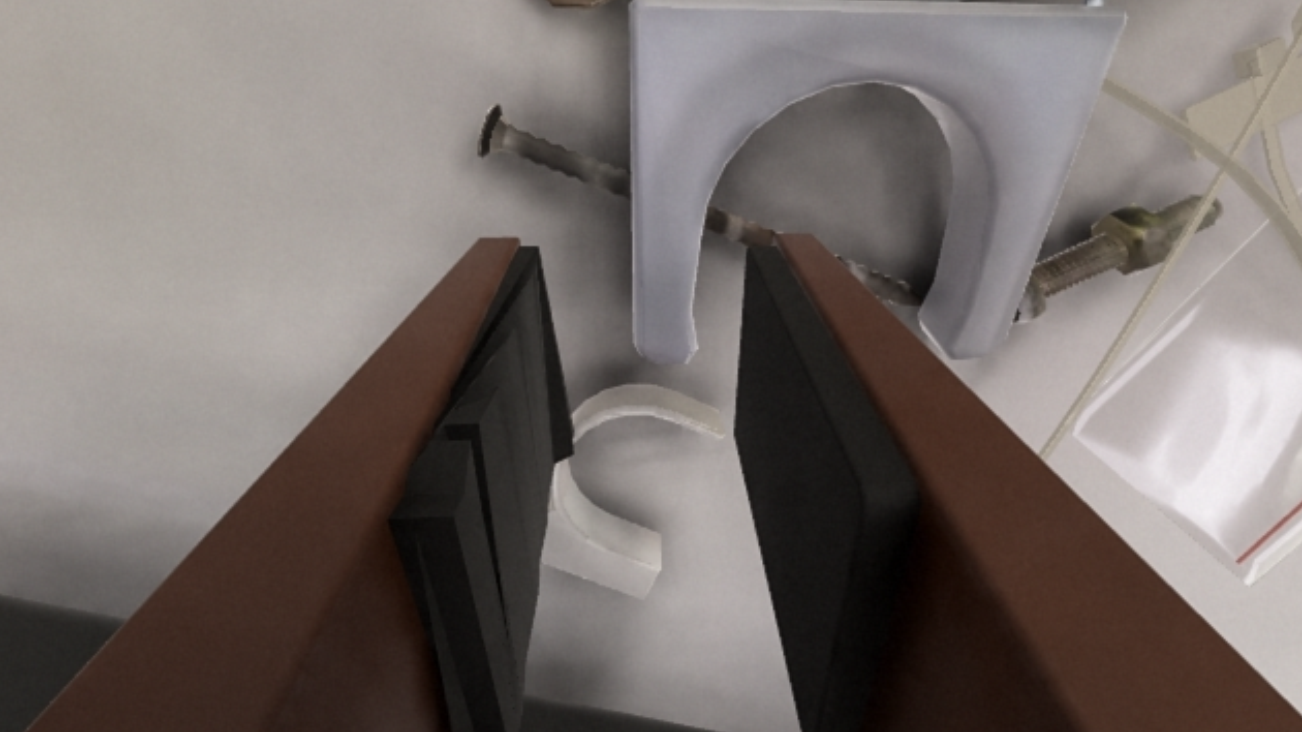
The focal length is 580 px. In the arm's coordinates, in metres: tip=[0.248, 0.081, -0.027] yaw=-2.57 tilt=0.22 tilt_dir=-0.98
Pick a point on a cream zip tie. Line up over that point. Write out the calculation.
Cream zip tie: at (1183, 236)
Going straight down, the gripper lands at: (647, 313)
Error right in the image ≈ 0.079 m
Error up in the image ≈ 0.009 m
Image right, in the arm's axes = (cos(yaw), sin(yaw)) = (cos(-2.57), sin(-2.57)) = (-0.841, -0.541)
Image up, in the arm's axes = (-sin(yaw), cos(yaw)) = (0.541, -0.841)
Move = error right × image right + error up × image up = 0.079 × (-0.841, -0.541) + 0.009 × (0.541, -0.841) = (-0.062, -0.050) m
Goal = tip + move = (0.248, 0.081) + (-0.062, -0.050) = (0.186, 0.031) m
Distance to move = √((-0.062)² + (-0.050)²) = 0.080 m
Lined up before the move (within 0.02 m)? 0.080 ≥ 0.02, so no
